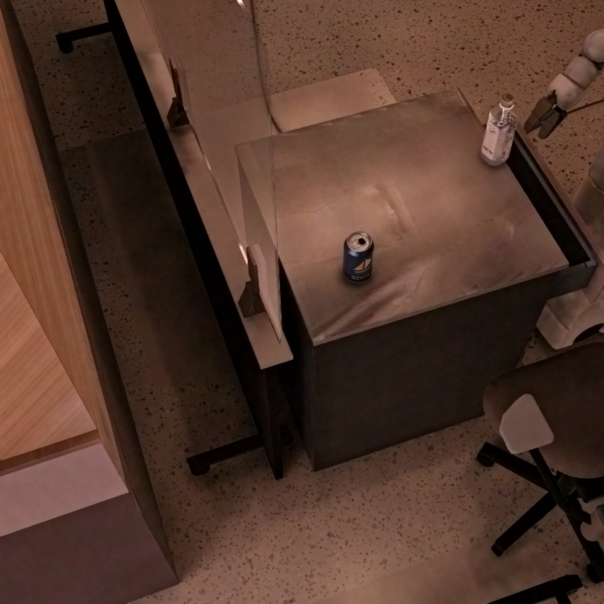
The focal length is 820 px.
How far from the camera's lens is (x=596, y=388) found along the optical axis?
84.52 inches

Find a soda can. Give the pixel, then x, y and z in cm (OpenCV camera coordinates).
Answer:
[353,247], at (11.1, -11.8, 177.5)

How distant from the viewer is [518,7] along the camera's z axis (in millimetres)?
3663

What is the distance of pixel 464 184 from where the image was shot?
2014mm

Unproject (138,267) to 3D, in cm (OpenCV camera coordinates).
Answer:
(-58.2, -12.5, 293.8)

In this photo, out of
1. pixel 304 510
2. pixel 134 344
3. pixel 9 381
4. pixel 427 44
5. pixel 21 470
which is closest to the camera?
pixel 9 381

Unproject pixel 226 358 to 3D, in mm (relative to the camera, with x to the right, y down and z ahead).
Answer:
(-250, 187, 2742)

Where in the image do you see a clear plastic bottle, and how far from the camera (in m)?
(503, 130), 1.930 m

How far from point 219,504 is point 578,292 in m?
1.27

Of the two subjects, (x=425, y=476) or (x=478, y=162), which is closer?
(x=478, y=162)

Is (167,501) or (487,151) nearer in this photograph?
(487,151)

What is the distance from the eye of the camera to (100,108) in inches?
131.83

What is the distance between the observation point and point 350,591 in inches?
92.28

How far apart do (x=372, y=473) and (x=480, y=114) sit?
1.59 m

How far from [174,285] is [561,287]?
1.37 metres

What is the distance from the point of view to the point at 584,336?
271.8 centimetres

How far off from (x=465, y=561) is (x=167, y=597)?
2.825ft

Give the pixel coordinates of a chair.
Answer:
[558, 427]

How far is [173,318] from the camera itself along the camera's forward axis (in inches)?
111.15

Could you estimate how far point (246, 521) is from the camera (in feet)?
8.04
